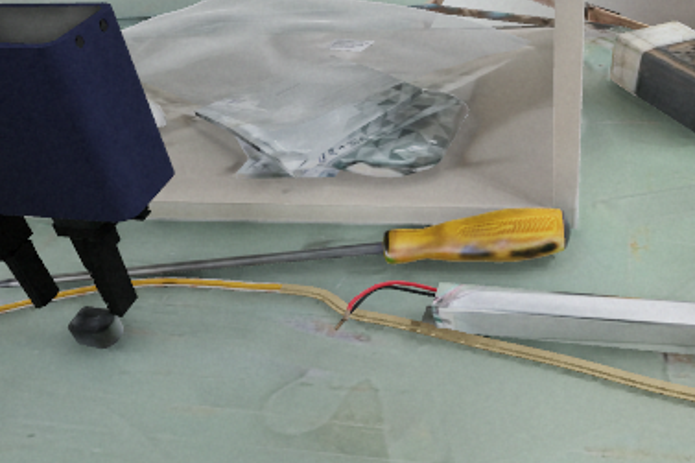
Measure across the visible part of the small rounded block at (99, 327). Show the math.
True size: about 3.0 cm
Opposite edges: (68, 323), (123, 331)
Size in the image = sqrt((123 - 68)^2 + (331 - 323)^2) = 56 px
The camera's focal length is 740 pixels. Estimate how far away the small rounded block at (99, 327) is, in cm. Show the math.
Depth = focal length * true size / size in the image = 740 * 3.0 / 56 = 39.6 cm
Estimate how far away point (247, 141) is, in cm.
53.3
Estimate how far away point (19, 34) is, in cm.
29.6
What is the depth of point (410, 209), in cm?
48.1
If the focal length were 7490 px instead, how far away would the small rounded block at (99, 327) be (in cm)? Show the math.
Depth = focal length * true size / size in the image = 7490 * 3.0 / 56 = 401.2 cm
